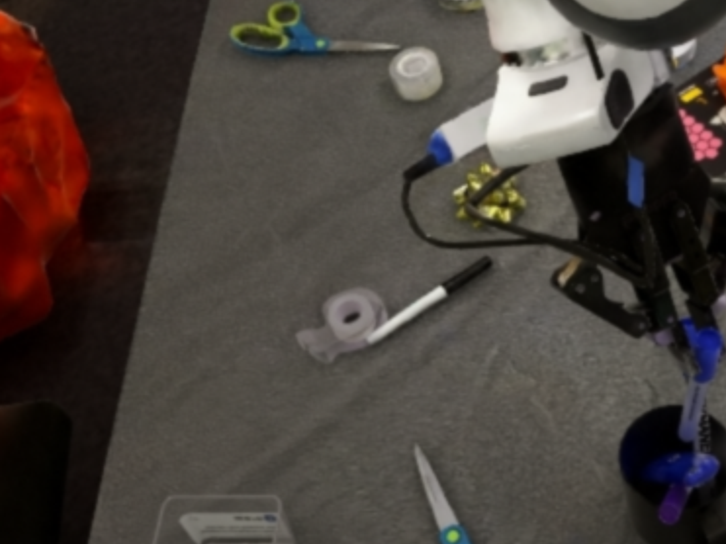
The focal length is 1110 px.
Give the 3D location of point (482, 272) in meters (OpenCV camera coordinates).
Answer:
(0.113, 0.001, 1.040)

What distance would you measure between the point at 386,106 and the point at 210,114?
0.666 ft

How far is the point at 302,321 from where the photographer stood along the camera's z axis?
3.474 ft

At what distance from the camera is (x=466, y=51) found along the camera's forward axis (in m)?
1.214

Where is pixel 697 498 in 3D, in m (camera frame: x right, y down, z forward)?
(0.255, 0.172, 0.830)

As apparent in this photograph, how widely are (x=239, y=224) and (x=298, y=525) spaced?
0.343 metres

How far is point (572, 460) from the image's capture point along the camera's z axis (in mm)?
909

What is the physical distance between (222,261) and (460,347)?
0.894 ft

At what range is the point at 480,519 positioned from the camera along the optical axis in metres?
0.901

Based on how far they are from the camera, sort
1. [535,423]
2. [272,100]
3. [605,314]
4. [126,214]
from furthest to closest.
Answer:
1. [126,214]
2. [272,100]
3. [535,423]
4. [605,314]

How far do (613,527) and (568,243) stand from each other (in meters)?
0.399

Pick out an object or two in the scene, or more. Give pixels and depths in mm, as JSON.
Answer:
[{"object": "clear container", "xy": [247, 525], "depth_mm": 912}]

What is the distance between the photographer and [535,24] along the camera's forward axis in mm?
551

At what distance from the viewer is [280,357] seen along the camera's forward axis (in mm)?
1042

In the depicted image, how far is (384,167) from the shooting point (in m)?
1.145

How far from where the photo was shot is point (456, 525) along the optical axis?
2.928ft

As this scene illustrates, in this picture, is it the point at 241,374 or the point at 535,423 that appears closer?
the point at 535,423

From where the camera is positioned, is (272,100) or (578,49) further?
(272,100)
